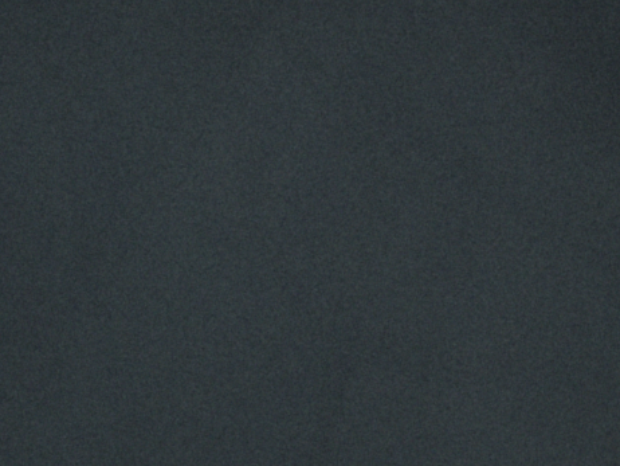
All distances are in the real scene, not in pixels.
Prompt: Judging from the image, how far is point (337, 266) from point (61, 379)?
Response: 5.0cm

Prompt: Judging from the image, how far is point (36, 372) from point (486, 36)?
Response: 10.1cm

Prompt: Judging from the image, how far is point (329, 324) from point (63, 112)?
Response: 6.1cm

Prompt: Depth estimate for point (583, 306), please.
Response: 62.8cm

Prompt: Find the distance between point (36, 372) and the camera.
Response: 61.7cm

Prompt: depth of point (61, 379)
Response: 61.7cm

